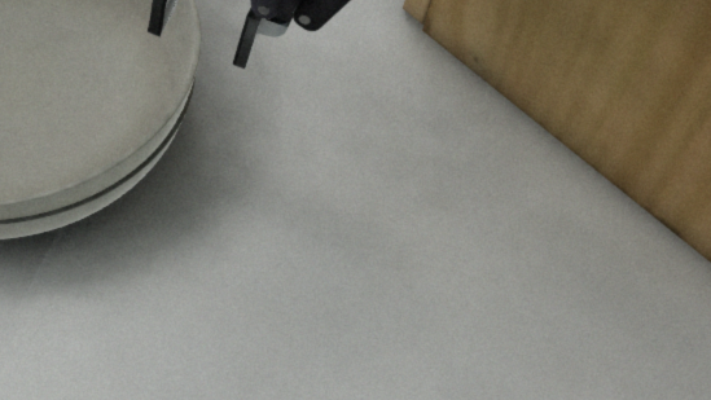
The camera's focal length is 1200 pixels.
**Question:** The spot at (121,113) and the spot at (361,246): distance? (Unit: inches)
**Answer:** Approximately 5.8in.

**Question:** The spot at (681,137) and the spot at (258,161): distance? (Unit: inches)
**Answer:** Approximately 9.1in.

**Question:** The spot at (487,233) and the spot at (690,246): distance? (Unit: inches)
**Answer:** Approximately 4.7in.

**Question:** Tell me the distance from the camera to the spot at (121,113). (Unit: inches)
**Answer:** Approximately 25.4in.

**Question:** Camera-to-spot at (487,233) range? (Unit: inches)
**Answer:** Approximately 26.3in.

**Question:** Tell me the distance from the camera to the spot at (361,246). (Unit: inches)
**Answer:** Approximately 25.6in.

**Question:** Distance of the spot at (690,246) from the lens? (Unit: inches)
**Answer:** Approximately 27.0in.

**Question:** depth from camera for the spot at (681,137)
(Unit: inches)
**Answer:** Approximately 25.4in.

